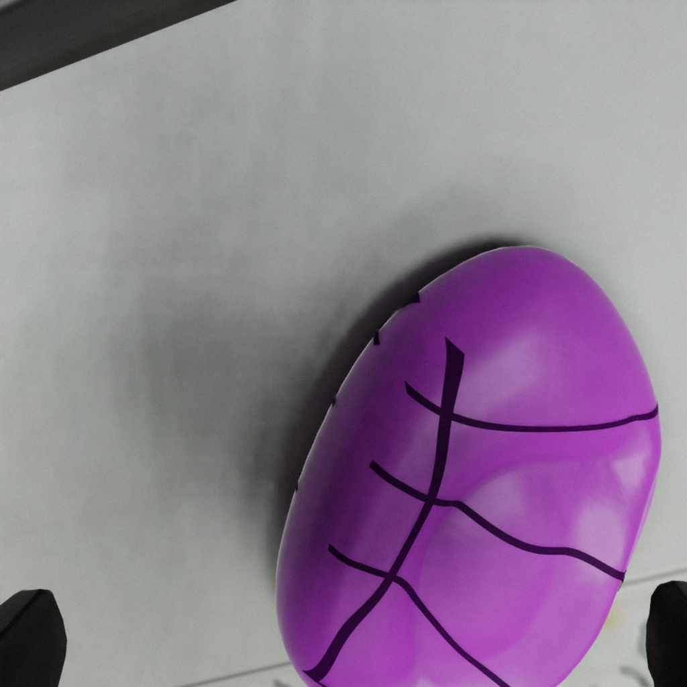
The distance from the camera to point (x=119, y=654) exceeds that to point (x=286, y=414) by 36 millimetres.
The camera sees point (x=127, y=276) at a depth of 199 millimetres.
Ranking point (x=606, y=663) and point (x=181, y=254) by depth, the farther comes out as point (x=606, y=663).
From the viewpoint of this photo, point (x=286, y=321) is 202 millimetres away.
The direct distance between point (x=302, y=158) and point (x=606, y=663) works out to 225 millimetres.
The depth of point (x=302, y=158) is 185 millimetres.
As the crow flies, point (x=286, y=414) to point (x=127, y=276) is 70 millimetres.
